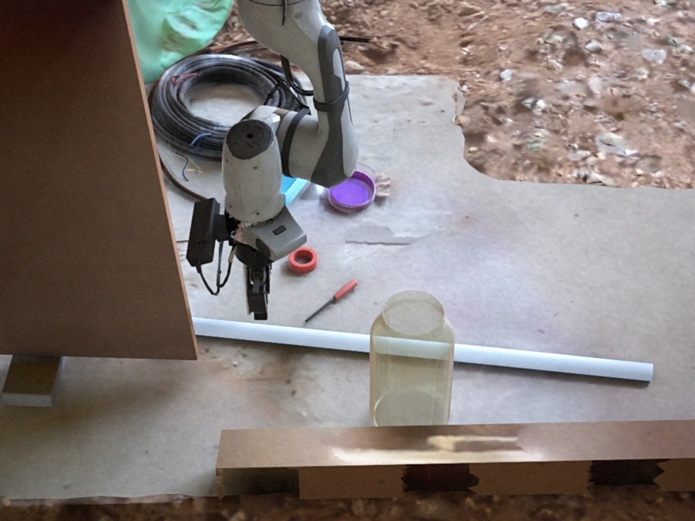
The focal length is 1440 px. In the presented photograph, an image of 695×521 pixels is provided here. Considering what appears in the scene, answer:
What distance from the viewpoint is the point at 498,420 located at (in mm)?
2215

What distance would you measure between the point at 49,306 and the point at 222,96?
79.0cm

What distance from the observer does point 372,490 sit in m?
2.101

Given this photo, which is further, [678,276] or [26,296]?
[678,276]

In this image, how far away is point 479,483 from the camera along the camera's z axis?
6.870 feet

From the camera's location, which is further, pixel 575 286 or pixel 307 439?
pixel 575 286

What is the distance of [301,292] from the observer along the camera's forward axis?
94.97 inches

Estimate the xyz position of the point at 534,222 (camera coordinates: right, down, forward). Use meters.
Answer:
(0.329, -0.067, 2.529)

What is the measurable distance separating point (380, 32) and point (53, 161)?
1301 millimetres

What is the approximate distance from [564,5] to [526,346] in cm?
95.2

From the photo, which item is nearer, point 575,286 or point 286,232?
point 286,232

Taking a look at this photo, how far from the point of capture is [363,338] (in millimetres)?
2300

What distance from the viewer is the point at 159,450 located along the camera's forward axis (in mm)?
2179

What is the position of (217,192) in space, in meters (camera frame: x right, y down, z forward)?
(-0.234, -0.123, 2.590)

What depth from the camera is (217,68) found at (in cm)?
280.2

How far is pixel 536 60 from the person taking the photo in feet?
9.399

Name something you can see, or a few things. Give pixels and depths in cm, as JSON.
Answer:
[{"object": "black coiled cable", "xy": [167, 125], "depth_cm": 268.7}, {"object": "clear jar", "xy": [409, 356], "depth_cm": 204.2}, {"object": "white plastic pipe", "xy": [603, 370], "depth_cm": 225.8}, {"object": "red tape roll", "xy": [298, 270], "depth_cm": 243.6}]

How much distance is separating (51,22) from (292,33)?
51.4cm
